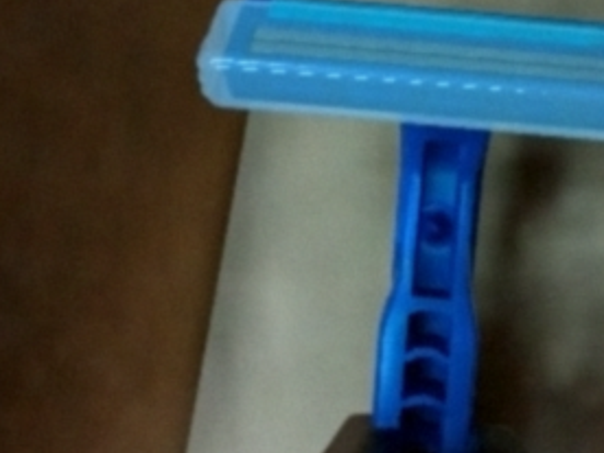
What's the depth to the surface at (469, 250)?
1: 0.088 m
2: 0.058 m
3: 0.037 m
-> 1: 0.088 m
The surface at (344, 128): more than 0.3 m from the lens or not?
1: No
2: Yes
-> 1: No
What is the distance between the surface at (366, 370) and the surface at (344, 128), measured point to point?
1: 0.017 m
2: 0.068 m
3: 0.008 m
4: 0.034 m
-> 4: 0.034 m
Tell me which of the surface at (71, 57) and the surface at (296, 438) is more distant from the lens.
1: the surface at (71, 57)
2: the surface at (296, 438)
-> 2: the surface at (296, 438)
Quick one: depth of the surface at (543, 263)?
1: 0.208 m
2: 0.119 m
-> 2: 0.119 m
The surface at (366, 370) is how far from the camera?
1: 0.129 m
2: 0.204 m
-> 1: 0.129 m
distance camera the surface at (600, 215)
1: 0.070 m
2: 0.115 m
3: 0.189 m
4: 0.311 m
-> 2: 0.115 m
